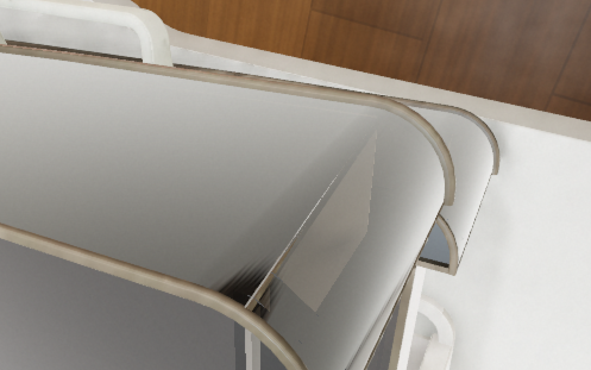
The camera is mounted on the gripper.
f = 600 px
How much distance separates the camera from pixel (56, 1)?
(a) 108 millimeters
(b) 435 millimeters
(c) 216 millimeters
c
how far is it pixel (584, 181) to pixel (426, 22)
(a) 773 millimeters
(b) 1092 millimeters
a
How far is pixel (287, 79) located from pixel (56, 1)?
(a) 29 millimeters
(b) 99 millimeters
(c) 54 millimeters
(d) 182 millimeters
b
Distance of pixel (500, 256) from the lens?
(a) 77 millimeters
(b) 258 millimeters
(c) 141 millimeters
b
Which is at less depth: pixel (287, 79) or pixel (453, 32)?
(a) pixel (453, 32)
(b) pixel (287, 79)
b
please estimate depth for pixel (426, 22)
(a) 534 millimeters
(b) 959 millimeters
b
